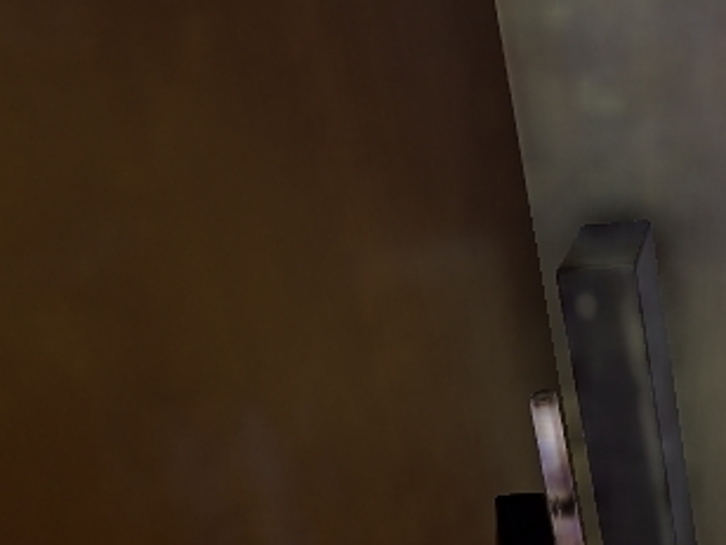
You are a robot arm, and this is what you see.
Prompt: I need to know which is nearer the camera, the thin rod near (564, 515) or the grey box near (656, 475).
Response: the thin rod

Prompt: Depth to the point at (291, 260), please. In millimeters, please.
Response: 203 millimeters

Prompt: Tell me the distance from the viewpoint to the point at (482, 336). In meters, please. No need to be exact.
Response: 0.30 meters

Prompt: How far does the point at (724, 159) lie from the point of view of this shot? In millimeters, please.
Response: 328 millimeters

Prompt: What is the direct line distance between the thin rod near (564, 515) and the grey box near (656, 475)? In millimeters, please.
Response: 108 millimeters

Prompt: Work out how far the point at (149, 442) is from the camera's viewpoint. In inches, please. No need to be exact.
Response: 6 inches

